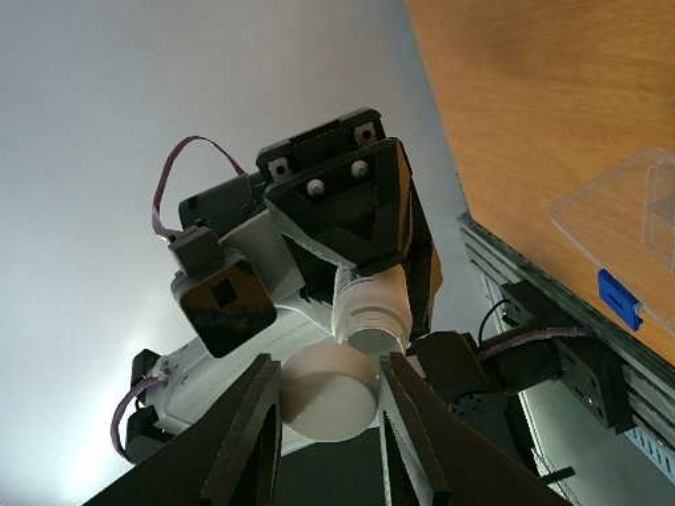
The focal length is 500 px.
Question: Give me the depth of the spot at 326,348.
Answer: 4.7 in, roughly.

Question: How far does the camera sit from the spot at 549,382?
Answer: It's about 28.0 in away.

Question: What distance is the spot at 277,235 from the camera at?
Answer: The camera is 10.4 in from the spot at 277,235.

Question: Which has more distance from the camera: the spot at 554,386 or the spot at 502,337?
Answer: The spot at 554,386 is more distant.

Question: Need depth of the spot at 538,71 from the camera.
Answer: Around 14.9 in.

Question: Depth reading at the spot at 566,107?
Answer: The spot at 566,107 sits about 14.2 in away.

